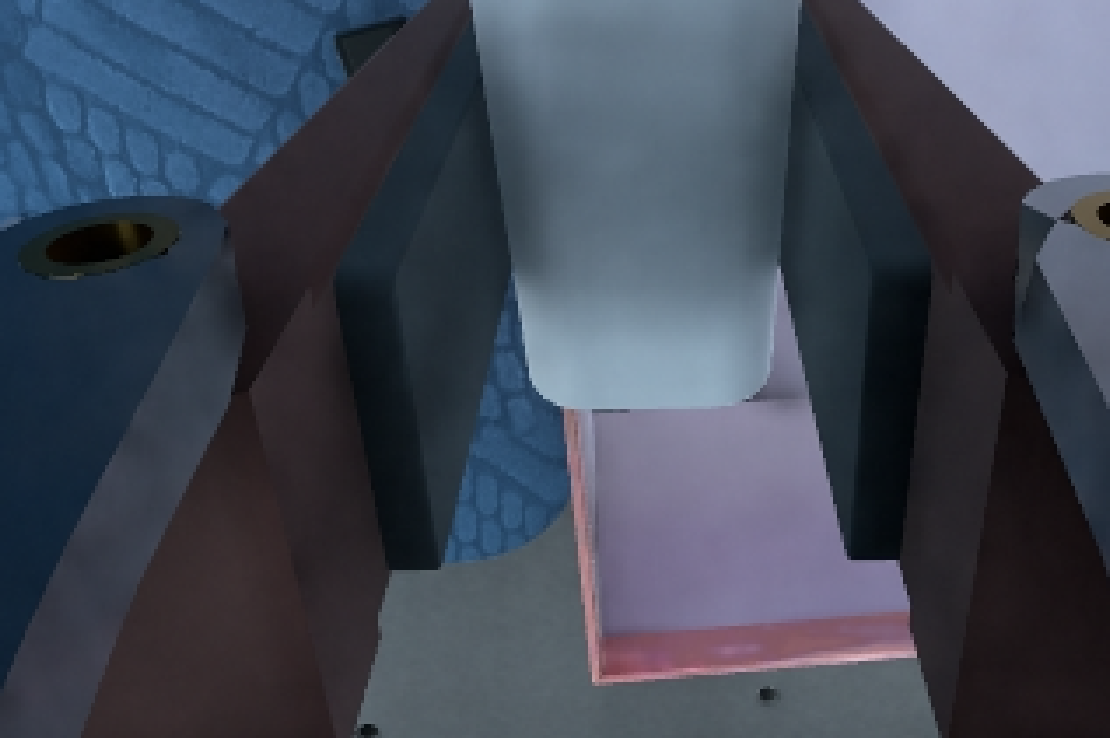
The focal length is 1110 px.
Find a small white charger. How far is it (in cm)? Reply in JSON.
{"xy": [663, 250], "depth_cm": 9.1}
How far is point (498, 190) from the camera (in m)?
0.091
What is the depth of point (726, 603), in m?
0.285
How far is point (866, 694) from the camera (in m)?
0.524
